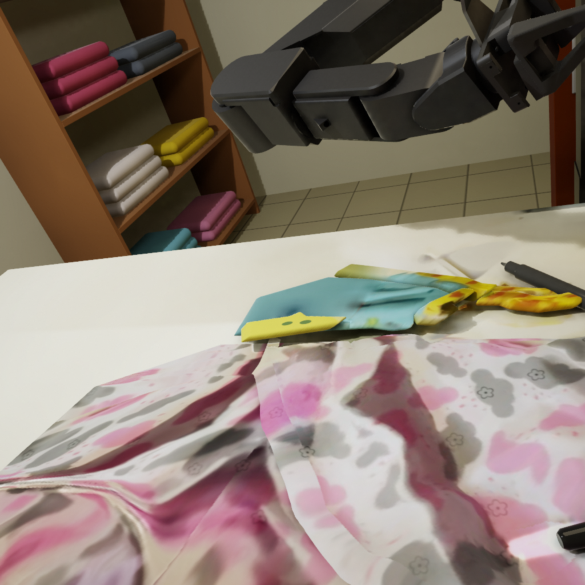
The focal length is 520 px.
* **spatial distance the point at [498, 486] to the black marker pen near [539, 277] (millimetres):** 271
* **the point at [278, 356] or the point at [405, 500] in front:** point at [405, 500]
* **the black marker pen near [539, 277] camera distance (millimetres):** 583
